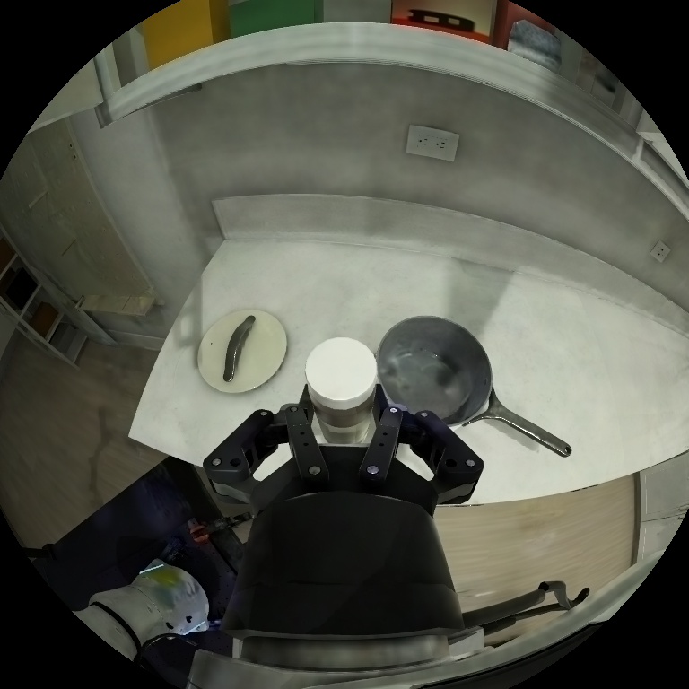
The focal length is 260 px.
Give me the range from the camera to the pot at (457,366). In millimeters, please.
499 millimeters
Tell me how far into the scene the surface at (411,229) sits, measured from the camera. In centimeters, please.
65.0 centimeters
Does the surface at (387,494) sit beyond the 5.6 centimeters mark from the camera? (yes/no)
yes
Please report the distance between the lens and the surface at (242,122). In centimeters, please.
43.4 centimeters
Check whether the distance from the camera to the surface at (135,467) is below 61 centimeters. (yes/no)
no
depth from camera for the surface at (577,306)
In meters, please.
0.630 meters
